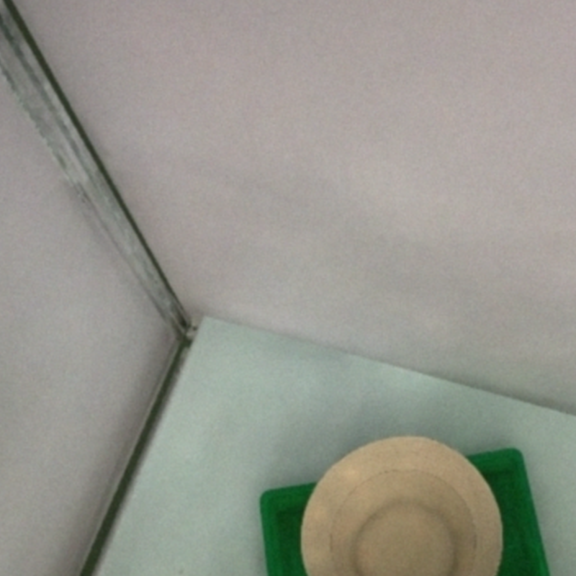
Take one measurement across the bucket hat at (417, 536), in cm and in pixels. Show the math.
Physical size ≈ 24.6 cm
Endpoints: (301, 536), (502, 536)
Apparent size = 502 − 301 = 201 px
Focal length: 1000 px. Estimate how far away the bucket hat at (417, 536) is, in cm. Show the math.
Distance from the camera = focal length × physical size / apparent size = 1000 × 24.6 / 201 = 122.4 cm
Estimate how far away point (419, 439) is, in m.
1.264
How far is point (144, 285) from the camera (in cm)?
138.6
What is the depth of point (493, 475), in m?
1.459
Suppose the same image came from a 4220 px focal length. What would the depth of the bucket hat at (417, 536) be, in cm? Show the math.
Distance from the camera = focal length × physical size / apparent size = 4220 × 24.6 / 201 = 516.5 cm
